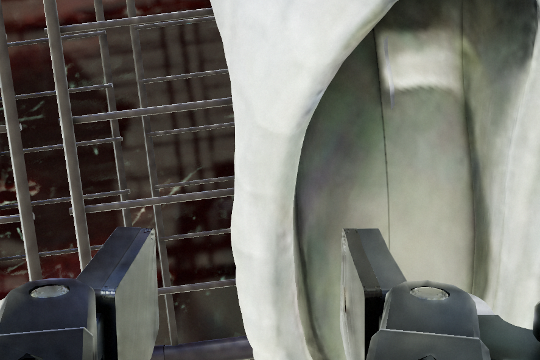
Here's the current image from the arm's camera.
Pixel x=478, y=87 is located 103 millimetres from the end effector's fingertips.
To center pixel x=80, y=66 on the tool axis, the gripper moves 138 millimetres to the left and 22 millimetres up.
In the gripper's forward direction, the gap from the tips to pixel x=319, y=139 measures 74 millimetres.
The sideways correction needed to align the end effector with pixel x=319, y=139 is 19 millimetres to the right.
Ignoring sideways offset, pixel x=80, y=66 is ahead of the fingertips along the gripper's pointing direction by 417 millimetres.
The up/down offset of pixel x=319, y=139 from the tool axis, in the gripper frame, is 16 millimetres up.
